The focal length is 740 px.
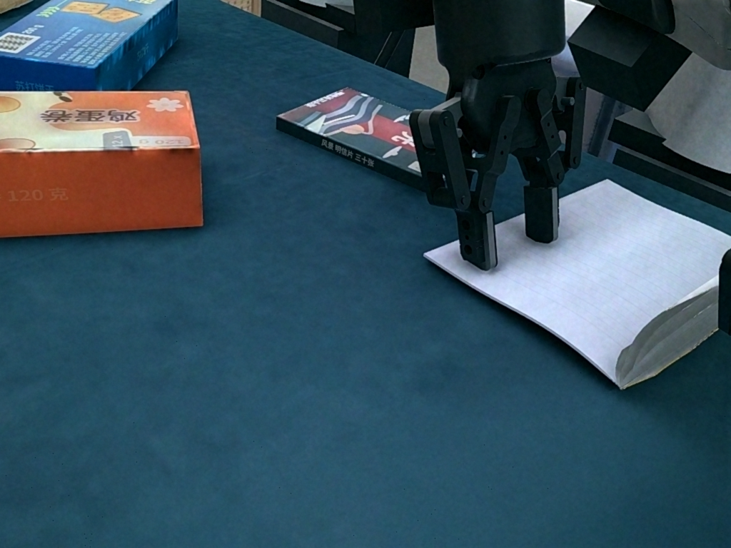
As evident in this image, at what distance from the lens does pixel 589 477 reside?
343mm

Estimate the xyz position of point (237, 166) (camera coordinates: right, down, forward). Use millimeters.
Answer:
(-96, -80, 552)

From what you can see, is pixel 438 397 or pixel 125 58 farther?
pixel 125 58

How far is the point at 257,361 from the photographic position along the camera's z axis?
382 mm

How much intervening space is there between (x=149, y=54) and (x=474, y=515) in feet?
1.751

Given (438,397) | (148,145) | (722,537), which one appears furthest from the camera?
(148,145)

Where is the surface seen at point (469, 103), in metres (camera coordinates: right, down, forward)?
(0.059, -0.097, 0.417)

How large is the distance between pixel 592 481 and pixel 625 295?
5.70 inches

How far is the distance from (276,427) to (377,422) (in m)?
0.048

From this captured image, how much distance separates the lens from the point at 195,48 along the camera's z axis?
74.6cm

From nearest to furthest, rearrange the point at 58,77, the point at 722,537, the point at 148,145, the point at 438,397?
the point at 722,537, the point at 438,397, the point at 148,145, the point at 58,77

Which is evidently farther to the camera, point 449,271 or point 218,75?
point 218,75

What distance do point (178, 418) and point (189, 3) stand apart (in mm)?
660

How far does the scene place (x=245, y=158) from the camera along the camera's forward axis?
22.19 inches

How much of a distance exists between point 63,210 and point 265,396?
186mm

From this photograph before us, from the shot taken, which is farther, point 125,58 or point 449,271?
point 125,58

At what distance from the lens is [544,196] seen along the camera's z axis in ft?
1.582

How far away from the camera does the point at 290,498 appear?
12.42 inches

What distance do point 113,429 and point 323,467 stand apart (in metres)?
0.097

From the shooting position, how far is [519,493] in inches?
13.01

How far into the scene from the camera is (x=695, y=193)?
0.623 meters

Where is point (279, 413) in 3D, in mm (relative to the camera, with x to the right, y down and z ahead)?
(-41, 67, 354)

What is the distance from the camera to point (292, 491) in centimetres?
31.9
